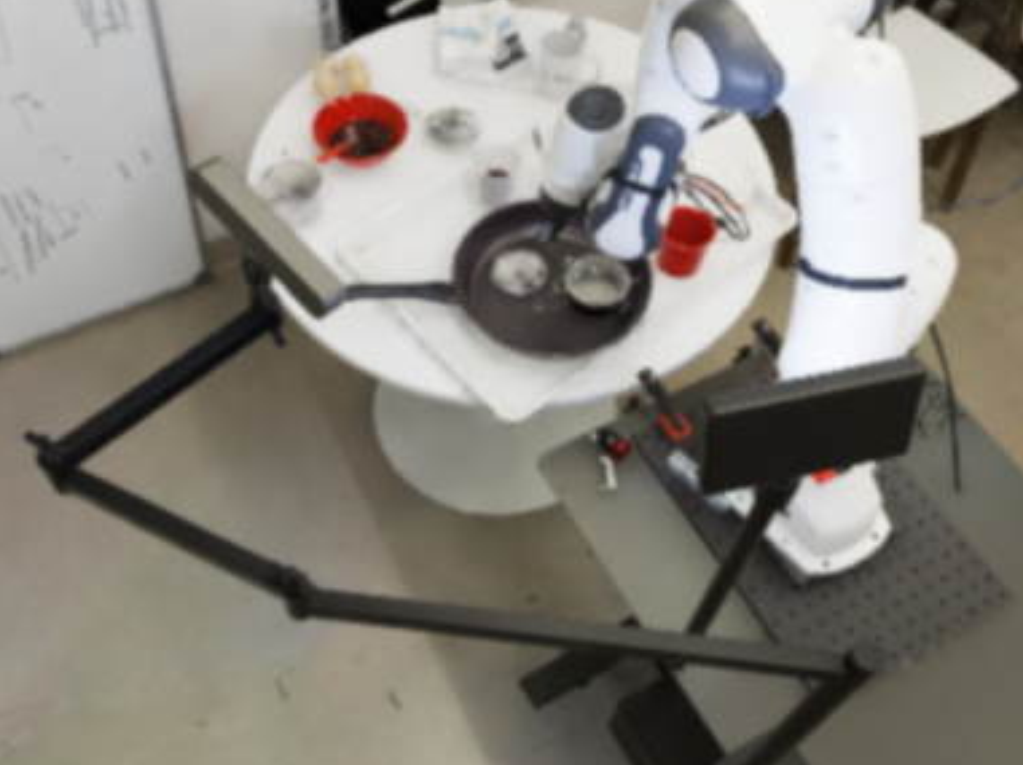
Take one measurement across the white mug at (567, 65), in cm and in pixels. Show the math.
Real size ≈ 12.1 cm
Endpoints: (537, 65), (604, 65)
Apparent size = 604 - 537 = 67 px
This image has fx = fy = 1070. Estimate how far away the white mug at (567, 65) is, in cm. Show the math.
Distance from the camera = focal length × real size / apparent size = 1070 × 12.1 / 67 = 193.2 cm
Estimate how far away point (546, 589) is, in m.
2.251
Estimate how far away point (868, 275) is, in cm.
102.8
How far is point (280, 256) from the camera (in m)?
0.925
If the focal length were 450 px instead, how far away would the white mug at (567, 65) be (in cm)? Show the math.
Distance from the camera = focal length × real size / apparent size = 450 × 12.1 / 67 = 81.3 cm
